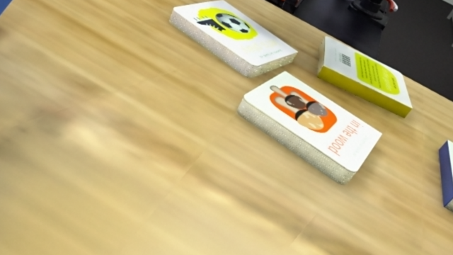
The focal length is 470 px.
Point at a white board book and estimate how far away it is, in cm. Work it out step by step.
Position in the image: (367, 74)
Edge pixels: (318, 54), (410, 100)
Apparent size = √((410 − 318)² + (100 − 54)²) = 103 px
Physical size ≈ 10.5 cm
Depth = focal length × physical size ÷ apparent size = 470 × 10.5 ÷ 103 = 47.9 cm
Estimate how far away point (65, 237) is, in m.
0.219
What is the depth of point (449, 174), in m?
0.394
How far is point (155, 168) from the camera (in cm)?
27.8
